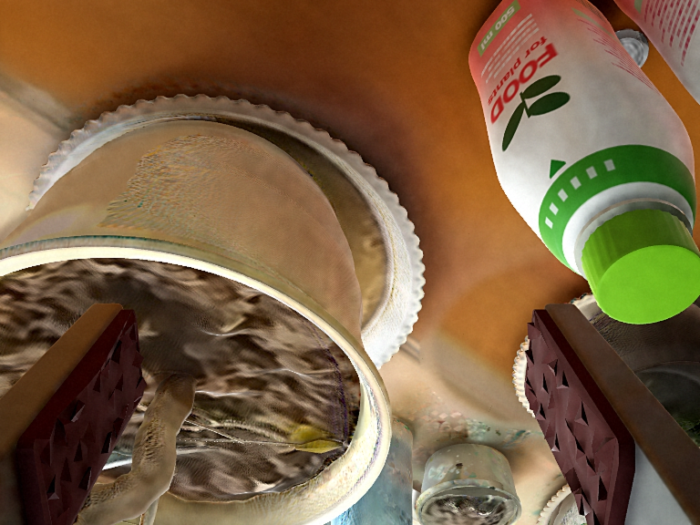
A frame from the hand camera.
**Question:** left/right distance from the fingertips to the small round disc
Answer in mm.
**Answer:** 147 millimeters right.

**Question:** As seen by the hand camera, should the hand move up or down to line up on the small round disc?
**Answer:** Up.

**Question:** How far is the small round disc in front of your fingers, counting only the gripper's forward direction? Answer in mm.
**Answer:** Approximately 244 millimeters.

